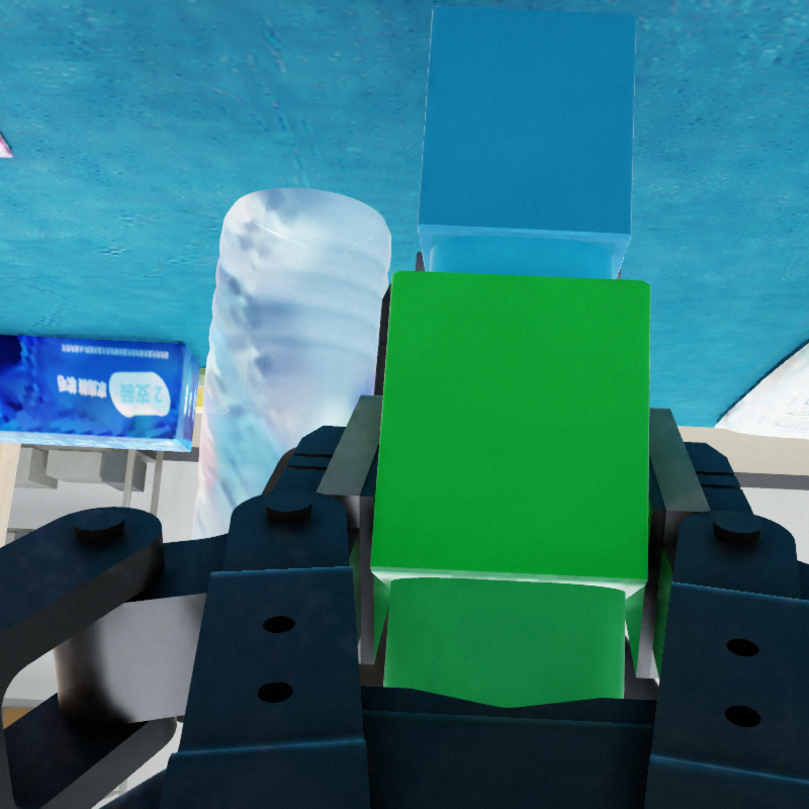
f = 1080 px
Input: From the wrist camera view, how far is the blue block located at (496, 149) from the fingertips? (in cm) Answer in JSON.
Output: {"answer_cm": 4.8}
